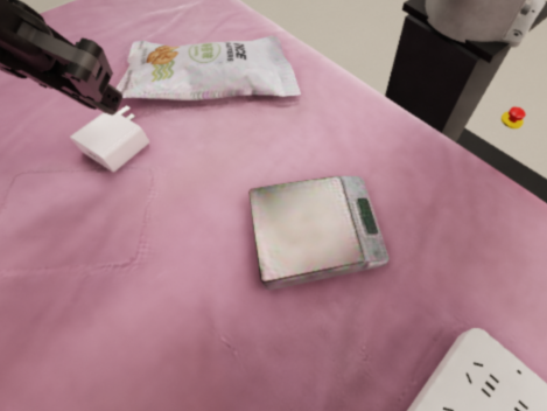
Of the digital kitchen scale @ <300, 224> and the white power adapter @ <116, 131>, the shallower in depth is the digital kitchen scale.
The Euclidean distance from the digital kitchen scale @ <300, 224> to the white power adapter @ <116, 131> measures 220 mm.
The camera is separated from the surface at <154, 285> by 342 mm.
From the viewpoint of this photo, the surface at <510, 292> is 296 mm away.
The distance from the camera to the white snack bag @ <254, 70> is 434 mm.
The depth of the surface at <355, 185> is 359 mm.
